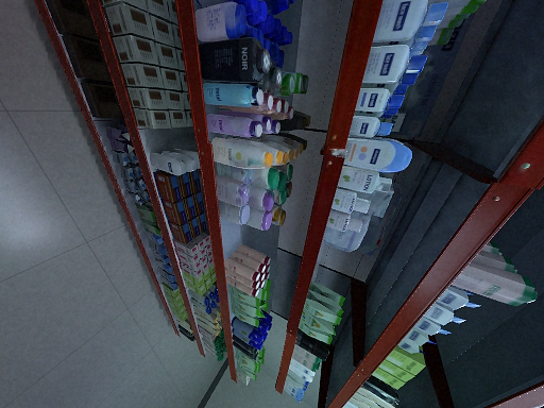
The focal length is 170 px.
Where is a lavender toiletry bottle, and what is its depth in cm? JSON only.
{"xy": [231, 196], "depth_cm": 50.9}
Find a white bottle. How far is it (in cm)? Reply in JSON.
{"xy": [386, 66], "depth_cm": 33.0}
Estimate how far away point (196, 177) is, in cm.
76.6
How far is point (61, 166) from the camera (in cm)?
75.0
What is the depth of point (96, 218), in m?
0.907
